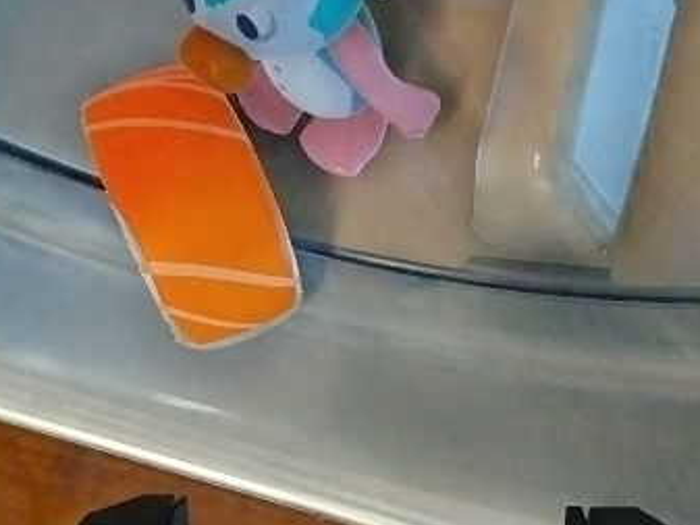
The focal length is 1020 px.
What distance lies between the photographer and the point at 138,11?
0.225 m

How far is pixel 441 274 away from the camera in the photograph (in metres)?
0.209

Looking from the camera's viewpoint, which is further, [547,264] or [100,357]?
[100,357]

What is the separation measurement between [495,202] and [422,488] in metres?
0.064

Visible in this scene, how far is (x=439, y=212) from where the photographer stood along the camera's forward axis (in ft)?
0.701

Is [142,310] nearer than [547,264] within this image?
No

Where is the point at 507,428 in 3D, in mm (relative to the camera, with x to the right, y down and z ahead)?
(32, 33, 206)

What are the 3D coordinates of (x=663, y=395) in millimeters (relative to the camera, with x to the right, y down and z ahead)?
(58, 25, 189)

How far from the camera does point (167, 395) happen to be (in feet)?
0.739

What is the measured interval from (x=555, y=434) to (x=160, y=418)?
0.285 ft

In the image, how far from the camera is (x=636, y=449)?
19.0 cm

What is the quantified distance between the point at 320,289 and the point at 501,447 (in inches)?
1.92

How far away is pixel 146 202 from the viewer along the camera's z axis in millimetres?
187

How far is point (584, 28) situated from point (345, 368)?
87 mm

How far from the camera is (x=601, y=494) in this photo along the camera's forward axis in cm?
19.2

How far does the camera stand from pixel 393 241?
21.4 centimetres

